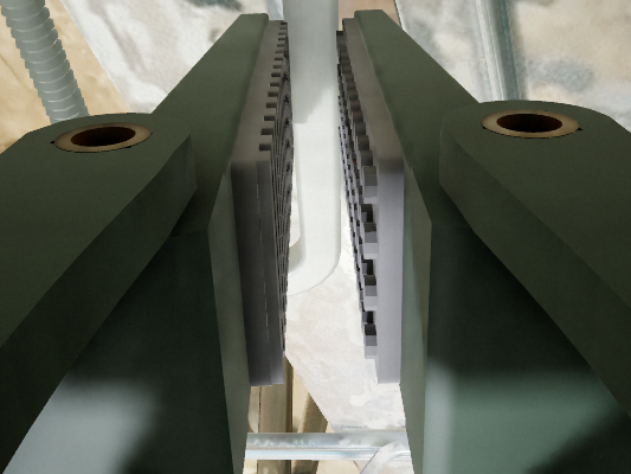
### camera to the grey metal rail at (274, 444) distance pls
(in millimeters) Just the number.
536

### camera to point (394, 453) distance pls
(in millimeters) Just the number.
498

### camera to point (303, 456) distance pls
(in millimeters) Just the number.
543

